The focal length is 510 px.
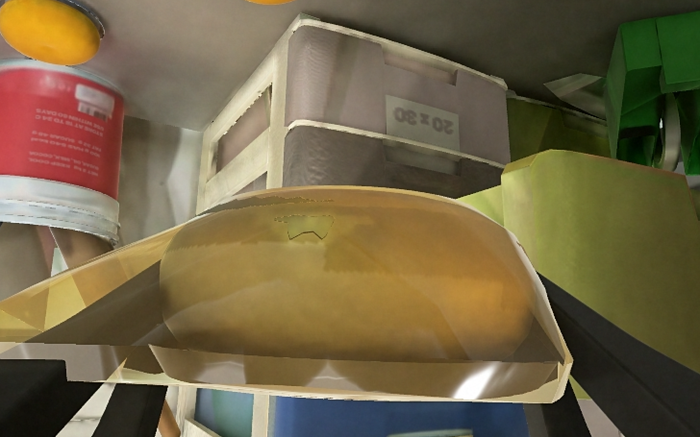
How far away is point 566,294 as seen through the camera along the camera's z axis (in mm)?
99

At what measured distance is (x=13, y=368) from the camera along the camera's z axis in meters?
0.068

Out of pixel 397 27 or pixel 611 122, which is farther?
pixel 611 122

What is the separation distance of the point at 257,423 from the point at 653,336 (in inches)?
11.99

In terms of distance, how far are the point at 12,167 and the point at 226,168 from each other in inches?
8.37

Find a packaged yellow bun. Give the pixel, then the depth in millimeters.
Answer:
[200, 296], 77 millimeters

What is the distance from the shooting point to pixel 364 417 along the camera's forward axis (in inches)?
15.53

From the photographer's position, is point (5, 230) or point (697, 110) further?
point (5, 230)

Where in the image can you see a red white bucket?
[61, 170]

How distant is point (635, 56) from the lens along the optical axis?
1.497 ft

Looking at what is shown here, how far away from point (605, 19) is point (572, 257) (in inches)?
14.25

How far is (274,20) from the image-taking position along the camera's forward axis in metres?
0.461

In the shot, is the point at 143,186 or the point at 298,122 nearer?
the point at 298,122

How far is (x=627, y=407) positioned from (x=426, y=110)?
0.428 m

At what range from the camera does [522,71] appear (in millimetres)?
554

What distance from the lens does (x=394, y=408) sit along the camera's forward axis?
408 millimetres

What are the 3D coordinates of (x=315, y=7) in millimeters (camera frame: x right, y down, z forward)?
(-30, -186, 441)

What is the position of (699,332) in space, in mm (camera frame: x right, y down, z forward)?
(138, 45, 212)

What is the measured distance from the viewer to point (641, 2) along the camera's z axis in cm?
43.7

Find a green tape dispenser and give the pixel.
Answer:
(665, 74)
